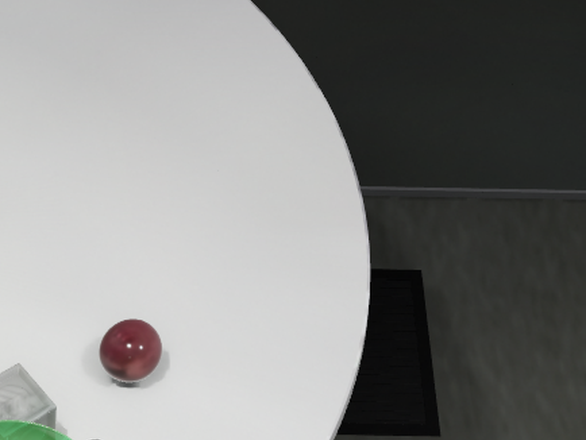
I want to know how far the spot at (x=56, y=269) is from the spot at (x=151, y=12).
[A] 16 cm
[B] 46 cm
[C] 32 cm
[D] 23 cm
[C]
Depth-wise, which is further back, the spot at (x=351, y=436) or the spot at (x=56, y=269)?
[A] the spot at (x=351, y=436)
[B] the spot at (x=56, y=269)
[A]
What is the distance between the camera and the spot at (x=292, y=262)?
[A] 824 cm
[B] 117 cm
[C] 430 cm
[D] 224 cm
[D]
